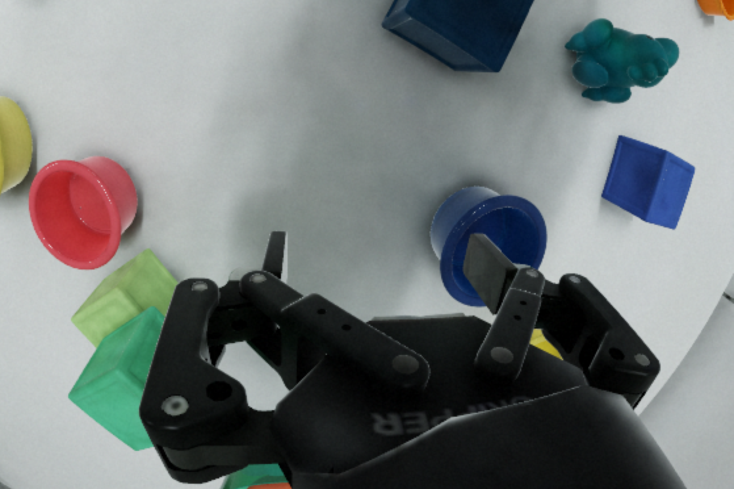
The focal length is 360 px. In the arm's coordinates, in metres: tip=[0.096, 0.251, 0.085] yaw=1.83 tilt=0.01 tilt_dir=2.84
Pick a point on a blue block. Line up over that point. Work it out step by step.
Blue block: pixel (654, 184)
Where the gripper would land: (358, 200)
Error right in the picture ≈ 0.207 m
Error up in the picture ≈ 0.036 m
Picture right, in the arm's axes = (cos(yaw), sin(yaw)) = (cos(1.83), sin(1.83)) = (-0.256, 0.967)
Picture up, in the arm's axes = (-sin(yaw), cos(yaw)) = (-0.967, -0.256)
Move = error right × picture right + error up × picture up = 0.207 × (-0.256, 0.967) + 0.036 × (-0.967, -0.256) = (-0.088, 0.191) m
Target = tip + move = (0.096, 0.251) + (-0.088, 0.191) = (0.008, 0.442) m
Distance to move = √((-0.088)² + 0.191²) = 0.210 m
Already lined up (within 0.02 m)? 0.210 ≥ 0.02, so no
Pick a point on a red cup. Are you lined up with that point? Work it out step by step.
Red cup: pixel (78, 195)
Where the gripper would land: (358, 200)
Error right in the picture ≈ -0.189 m
Error up in the picture ≈ 0.004 m
Picture right, in the arm's axes = (cos(yaw), sin(yaw)) = (cos(1.83), sin(1.83)) = (-0.256, 0.967)
Picture up, in the arm's axes = (-sin(yaw), cos(yaw)) = (-0.967, -0.256)
Move = error right × picture right + error up × picture up = -0.189 × (-0.256, 0.967) + 0.004 × (-0.967, -0.256) = (0.045, -0.184) m
Target = tip + move = (0.096, 0.251) + (0.045, -0.184) = (0.141, 0.067) m
Distance to move = √(0.045² + (-0.184)²) = 0.189 m
Lined up (within 0.02 m)? 0.189 ≥ 0.02, so no
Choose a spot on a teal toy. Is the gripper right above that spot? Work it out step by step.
Teal toy: pixel (608, 67)
Where the gripper would land: (358, 200)
Error right in the picture ≈ 0.155 m
Error up in the picture ≈ 0.106 m
Picture right, in the arm's axes = (cos(yaw), sin(yaw)) = (cos(1.83), sin(1.83)) = (-0.256, 0.967)
Picture up, in the arm's axes = (-sin(yaw), cos(yaw)) = (-0.967, -0.256)
Move = error right × picture right + error up × picture up = 0.155 × (-0.256, 0.967) + 0.106 × (-0.967, -0.256) = (-0.142, 0.123) m
Target = tip + move = (0.096, 0.251) + (-0.142, 0.123) = (-0.046, 0.374) m
Distance to move = √((-0.142)² + 0.123²) = 0.188 m
Lined up (within 0.02 m)? 0.188 ≥ 0.02, so no
